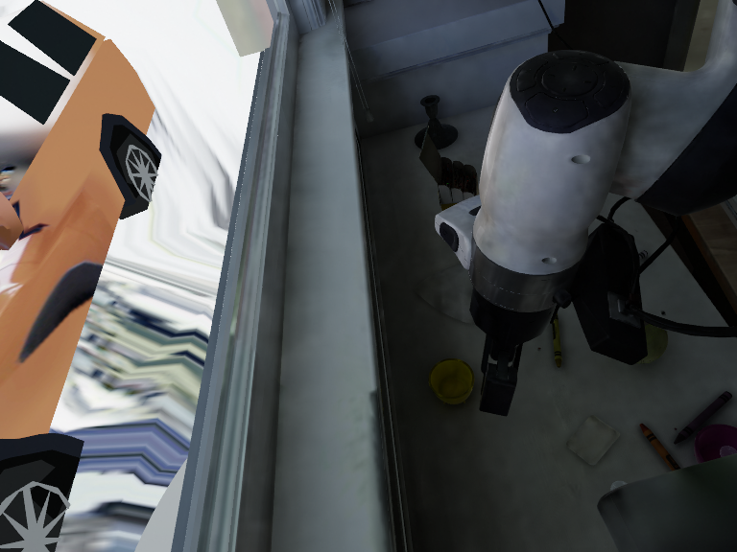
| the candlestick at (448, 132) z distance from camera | 105 centimetres |
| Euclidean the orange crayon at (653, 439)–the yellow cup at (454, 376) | 24 centimetres |
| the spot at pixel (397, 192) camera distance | 98 centimetres |
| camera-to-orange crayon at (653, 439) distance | 56 centimetres |
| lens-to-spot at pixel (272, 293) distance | 43 centimetres |
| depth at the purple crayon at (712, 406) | 56 centimetres |
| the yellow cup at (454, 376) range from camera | 67 centimetres |
